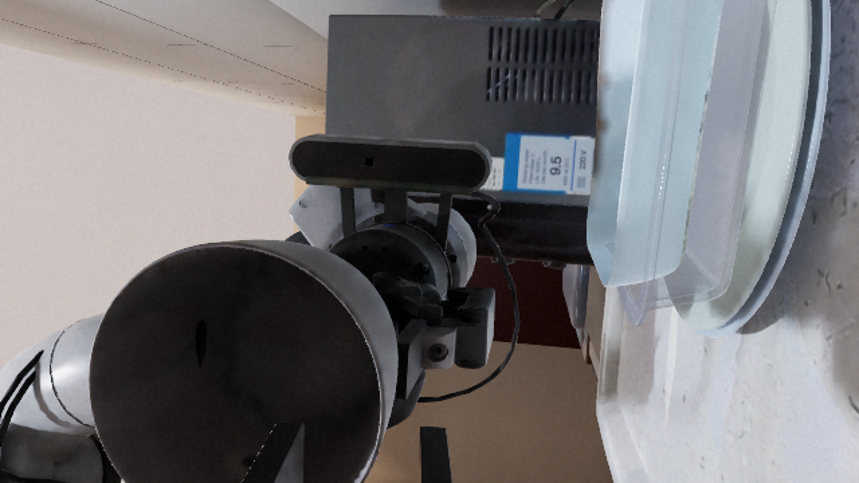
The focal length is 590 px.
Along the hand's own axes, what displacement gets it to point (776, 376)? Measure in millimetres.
right by 196 mm, down by 26 mm and forward by 137 mm
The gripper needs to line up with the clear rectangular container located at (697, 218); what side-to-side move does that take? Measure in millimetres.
right by 150 mm
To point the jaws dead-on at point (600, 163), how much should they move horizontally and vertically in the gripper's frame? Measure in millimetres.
right by 151 mm and up by 84 mm
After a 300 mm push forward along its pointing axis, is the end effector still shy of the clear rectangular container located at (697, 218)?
no
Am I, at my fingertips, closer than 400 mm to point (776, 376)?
yes
